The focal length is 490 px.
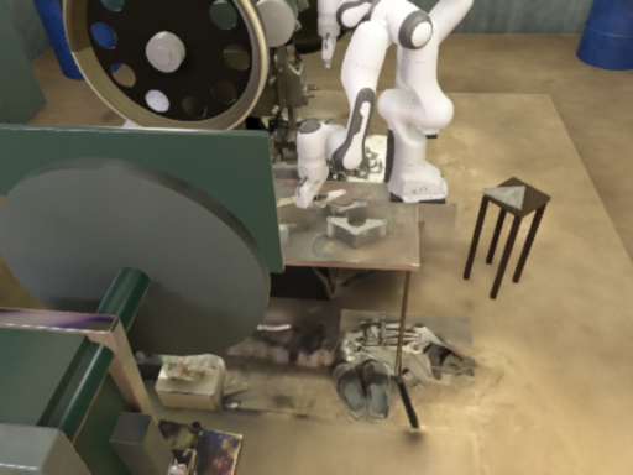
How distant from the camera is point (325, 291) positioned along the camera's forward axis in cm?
247.5

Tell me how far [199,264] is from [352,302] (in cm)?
158.9

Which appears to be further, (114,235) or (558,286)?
(558,286)

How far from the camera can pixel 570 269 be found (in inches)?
103.33

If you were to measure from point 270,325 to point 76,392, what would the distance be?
160.9 cm

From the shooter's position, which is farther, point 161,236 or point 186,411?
point 186,411

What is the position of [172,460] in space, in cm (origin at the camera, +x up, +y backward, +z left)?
(-52.7, -115.2, 34.0)

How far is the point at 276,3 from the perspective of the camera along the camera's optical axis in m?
1.59

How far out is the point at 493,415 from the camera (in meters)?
2.04

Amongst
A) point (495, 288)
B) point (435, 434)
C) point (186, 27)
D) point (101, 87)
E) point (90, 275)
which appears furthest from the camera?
point (495, 288)

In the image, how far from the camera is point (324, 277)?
8.076ft

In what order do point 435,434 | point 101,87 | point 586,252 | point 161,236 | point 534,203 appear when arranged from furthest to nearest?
point 586,252, point 534,203, point 435,434, point 101,87, point 161,236

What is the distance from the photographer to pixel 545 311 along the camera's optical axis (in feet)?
7.96

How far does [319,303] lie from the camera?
8.255 ft

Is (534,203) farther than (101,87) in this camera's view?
Yes

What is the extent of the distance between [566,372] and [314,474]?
3.936ft

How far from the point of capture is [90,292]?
3.675 feet

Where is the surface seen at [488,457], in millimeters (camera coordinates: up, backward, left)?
(-864, -1919, -679)

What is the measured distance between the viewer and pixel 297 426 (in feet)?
6.70

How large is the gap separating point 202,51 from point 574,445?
80.69 inches

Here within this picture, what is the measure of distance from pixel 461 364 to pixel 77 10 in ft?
6.67

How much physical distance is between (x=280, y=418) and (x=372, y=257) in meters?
0.90

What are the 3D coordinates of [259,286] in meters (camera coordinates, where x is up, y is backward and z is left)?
(-0.104, -1.037, 0.122)
